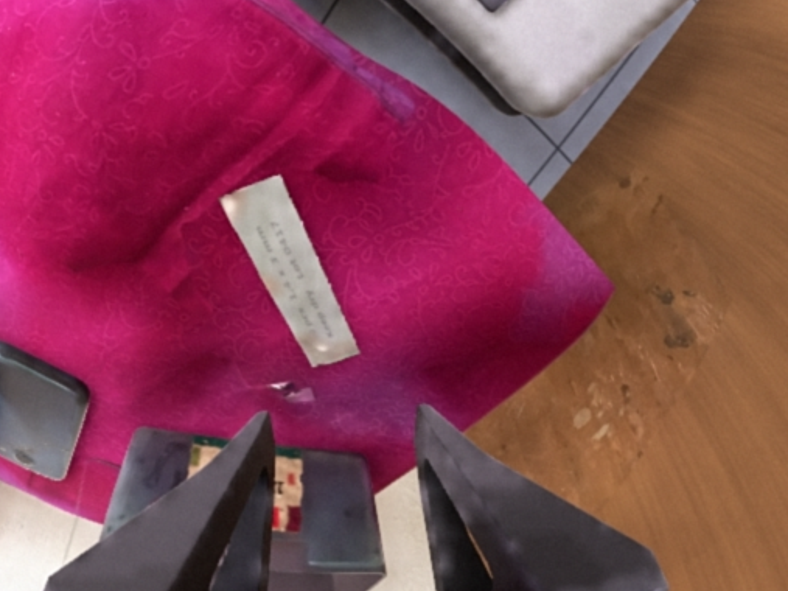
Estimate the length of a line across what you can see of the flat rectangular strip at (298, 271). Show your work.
Physical size ≈ 2.3 cm
Edge pixels: (266, 286), (320, 261)
Size in pixels = √((320 − 266)² + (286 − 261)²) = 60 px
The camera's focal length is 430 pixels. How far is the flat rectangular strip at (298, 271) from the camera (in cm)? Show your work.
Depth = focal length × physical size ÷ size in pixels = 430 × 2.3 ÷ 60 = 16.5 cm
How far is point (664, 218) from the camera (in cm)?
38.3
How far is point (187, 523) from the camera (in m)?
0.060
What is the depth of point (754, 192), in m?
0.272
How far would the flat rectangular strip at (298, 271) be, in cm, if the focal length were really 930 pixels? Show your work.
Depth = focal length × physical size ÷ size in pixels = 930 × 2.3 ÷ 60 = 35.6 cm
